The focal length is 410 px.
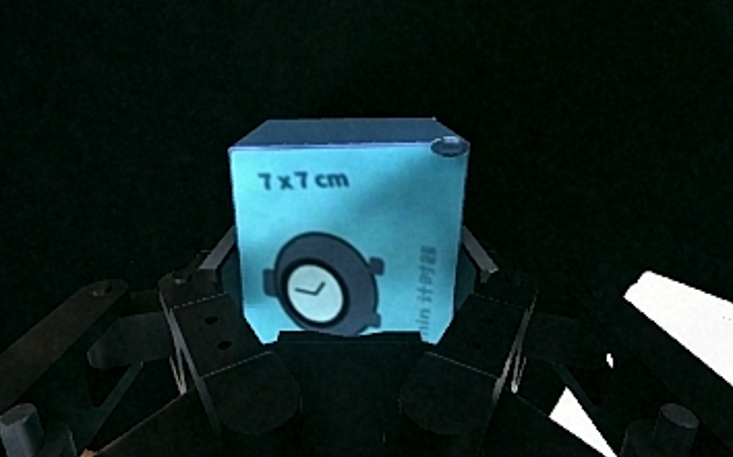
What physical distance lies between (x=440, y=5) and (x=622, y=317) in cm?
15.6

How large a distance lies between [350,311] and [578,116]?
15.9 centimetres

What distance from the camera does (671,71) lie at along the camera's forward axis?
0.671ft

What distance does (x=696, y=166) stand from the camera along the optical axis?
224 mm

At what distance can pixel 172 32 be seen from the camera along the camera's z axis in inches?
7.23

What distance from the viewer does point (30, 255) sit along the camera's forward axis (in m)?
0.22

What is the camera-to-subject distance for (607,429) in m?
0.09

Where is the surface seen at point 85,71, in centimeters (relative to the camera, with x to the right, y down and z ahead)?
(-13.9, -7.8, 18.8)

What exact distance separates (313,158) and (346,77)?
0.10 meters

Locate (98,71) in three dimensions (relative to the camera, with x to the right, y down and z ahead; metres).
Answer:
(-0.133, -0.078, 0.188)

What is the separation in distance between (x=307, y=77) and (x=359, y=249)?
0.11 m

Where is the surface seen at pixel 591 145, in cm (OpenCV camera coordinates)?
(11.5, -4.5, 21.7)

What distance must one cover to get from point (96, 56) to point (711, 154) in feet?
1.04

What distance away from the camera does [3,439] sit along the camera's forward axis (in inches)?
2.54

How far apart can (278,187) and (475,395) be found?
3.20 inches

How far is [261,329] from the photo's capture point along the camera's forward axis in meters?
0.14

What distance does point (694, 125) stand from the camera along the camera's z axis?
216mm

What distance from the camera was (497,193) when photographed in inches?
8.82
